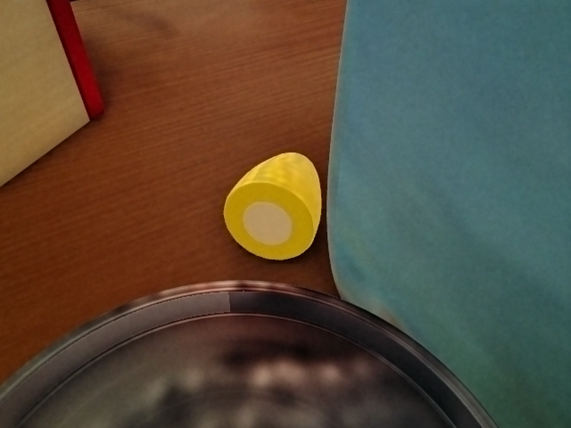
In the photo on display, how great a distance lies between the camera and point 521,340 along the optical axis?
68mm

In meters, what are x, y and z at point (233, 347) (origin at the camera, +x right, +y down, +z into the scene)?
(-0.006, 0.016, 0.053)

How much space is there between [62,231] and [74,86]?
0.209ft

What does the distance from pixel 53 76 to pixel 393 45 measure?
157 millimetres

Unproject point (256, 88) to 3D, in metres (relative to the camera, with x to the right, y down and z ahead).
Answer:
(-0.014, -0.061, 0.223)

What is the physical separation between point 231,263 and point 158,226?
32 mm

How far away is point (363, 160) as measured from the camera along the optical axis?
0.080 m

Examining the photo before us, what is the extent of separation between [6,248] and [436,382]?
0.508ft

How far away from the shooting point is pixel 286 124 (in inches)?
8.08

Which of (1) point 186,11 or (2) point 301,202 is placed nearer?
(2) point 301,202

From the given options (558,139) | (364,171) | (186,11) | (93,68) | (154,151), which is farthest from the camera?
(186,11)

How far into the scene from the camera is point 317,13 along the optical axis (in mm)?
277

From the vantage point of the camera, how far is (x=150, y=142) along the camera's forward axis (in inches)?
7.66

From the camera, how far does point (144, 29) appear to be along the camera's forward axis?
0.257m

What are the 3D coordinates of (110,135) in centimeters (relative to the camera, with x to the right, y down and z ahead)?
(-7.5, -3.4, 19.7)

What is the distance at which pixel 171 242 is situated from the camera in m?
0.160

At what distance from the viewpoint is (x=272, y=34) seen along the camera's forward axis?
25.8 cm

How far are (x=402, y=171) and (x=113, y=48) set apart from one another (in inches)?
8.60

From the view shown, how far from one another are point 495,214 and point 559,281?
0.011 metres

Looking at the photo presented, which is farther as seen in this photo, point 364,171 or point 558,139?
point 364,171

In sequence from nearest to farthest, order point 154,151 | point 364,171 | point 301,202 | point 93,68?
1. point 364,171
2. point 301,202
3. point 154,151
4. point 93,68

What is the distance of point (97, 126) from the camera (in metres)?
0.200
